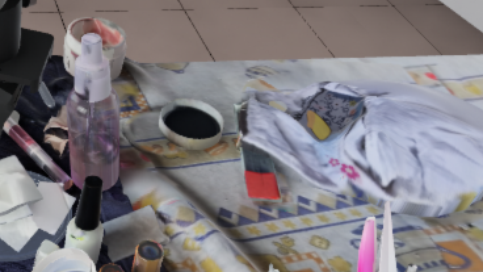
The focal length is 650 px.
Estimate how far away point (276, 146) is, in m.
0.622
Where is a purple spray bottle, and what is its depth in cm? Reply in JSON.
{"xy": [88, 133], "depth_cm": 50.8}
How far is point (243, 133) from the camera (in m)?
0.641
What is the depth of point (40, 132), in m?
0.599
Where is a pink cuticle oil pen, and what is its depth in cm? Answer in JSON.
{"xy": [16, 134], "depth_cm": 57.9}
